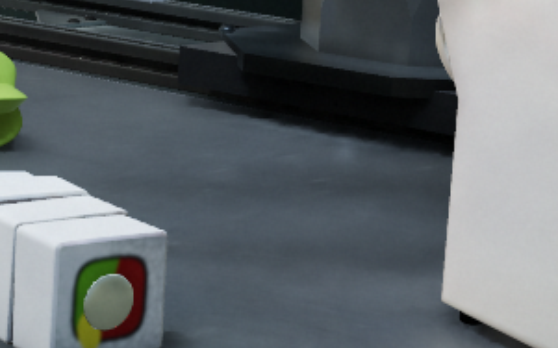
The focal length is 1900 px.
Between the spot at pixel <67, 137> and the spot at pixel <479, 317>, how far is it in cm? 31.6
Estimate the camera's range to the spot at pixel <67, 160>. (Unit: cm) 79.8
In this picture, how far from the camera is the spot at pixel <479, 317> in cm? 57.6
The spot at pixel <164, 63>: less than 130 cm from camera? yes
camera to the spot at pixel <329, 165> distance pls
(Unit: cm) 82.5
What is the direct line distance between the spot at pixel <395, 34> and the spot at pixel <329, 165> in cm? 10.5
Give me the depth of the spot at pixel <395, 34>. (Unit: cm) 90.2
